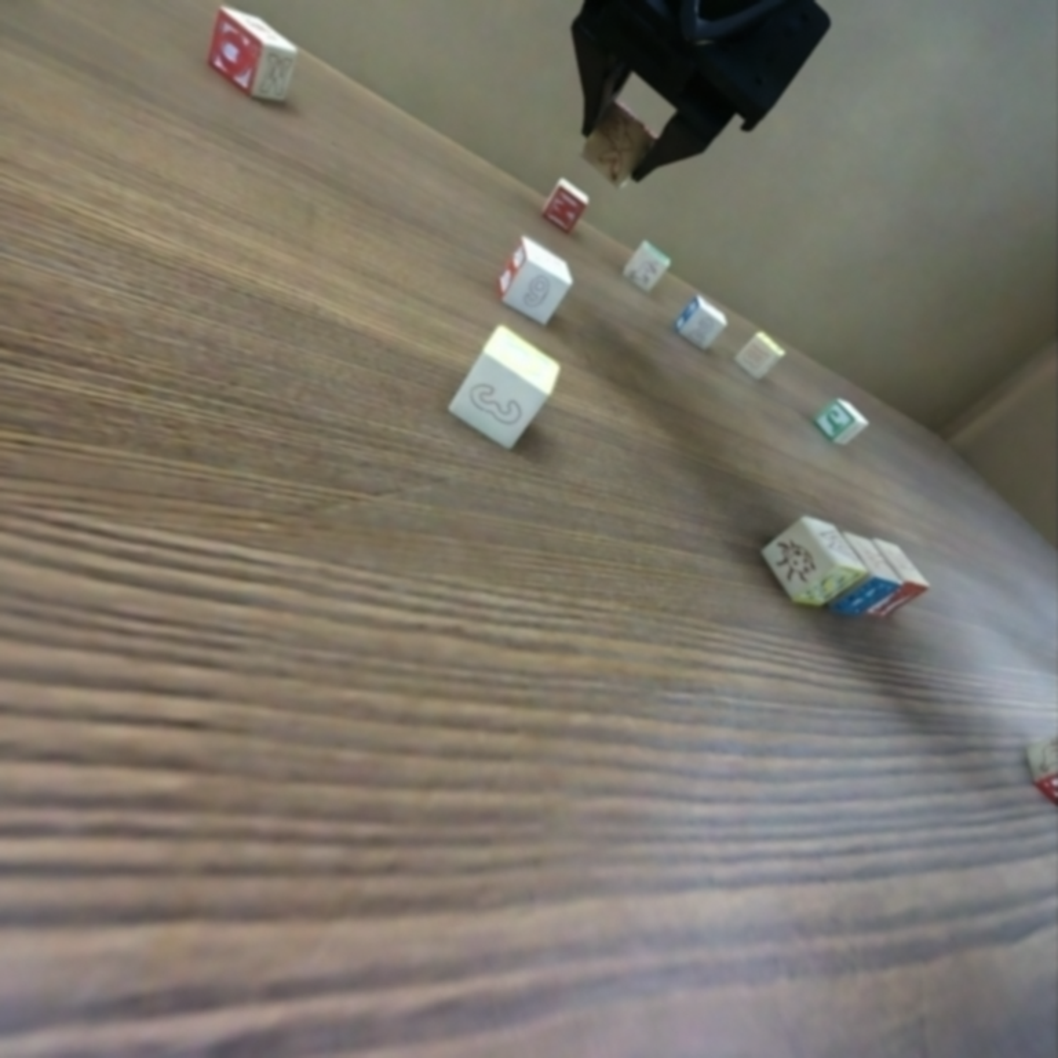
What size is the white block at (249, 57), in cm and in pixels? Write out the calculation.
Physical size ≈ 4.2 cm
Endpoints: (240, 90), (261, 20)
Apparent size = sqrt((261 - 240)^2 + (90 - 20)^2) = 73 px
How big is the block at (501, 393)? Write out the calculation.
Physical size ≈ 4.1 cm
Endpoints: (479, 429), (532, 347)
Apparent size = sqrt((532 - 479)^2 + (429 - 347)^2) = 98 px
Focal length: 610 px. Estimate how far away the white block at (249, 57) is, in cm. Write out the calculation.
Distance = focal length * physical size / apparent size = 610 * 4.2 / 73 = 35.1 cm
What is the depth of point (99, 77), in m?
0.263
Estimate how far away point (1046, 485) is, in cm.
96.7
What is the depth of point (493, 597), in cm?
18.4
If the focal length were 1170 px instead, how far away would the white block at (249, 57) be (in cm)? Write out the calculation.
Distance = focal length * physical size / apparent size = 1170 * 4.2 / 73 = 67.3 cm
